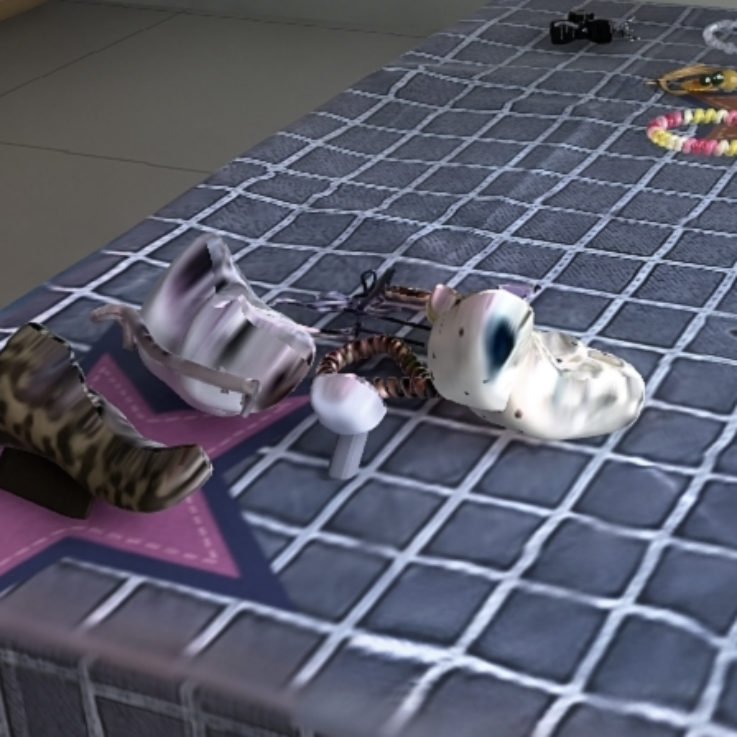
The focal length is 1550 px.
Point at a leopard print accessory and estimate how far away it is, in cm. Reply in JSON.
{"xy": [64, 463], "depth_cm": 55.6}
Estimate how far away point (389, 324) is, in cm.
69.9
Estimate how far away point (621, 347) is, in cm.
67.0
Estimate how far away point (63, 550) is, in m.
0.546
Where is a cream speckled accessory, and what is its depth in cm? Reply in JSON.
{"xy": [581, 389], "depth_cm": 59.3}
